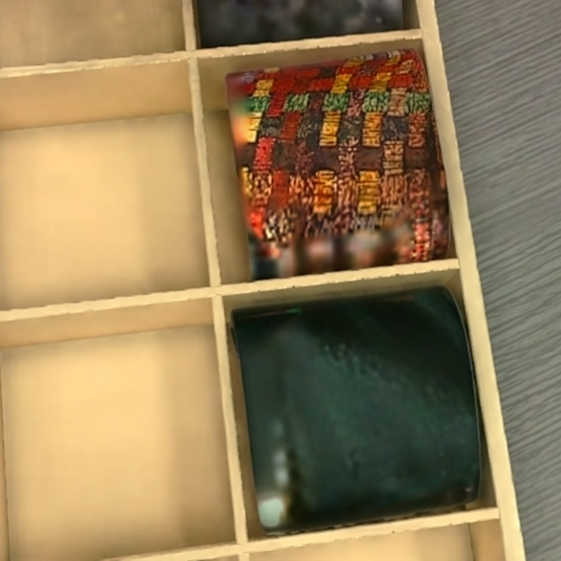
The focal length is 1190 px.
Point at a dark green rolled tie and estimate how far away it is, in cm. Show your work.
Pixel: (374, 432)
Opposite edges: (246, 422), (474, 388)
Size in the image = √((474 - 246)² + (422 - 388)²) = 231 px
Real size ≈ 6.8 cm
Depth = focal length · real size / size in the image = 1190 · 6.8 / 231 = 35.0 cm
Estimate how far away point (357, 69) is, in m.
0.372
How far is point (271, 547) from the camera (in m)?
0.338
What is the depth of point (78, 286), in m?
0.406
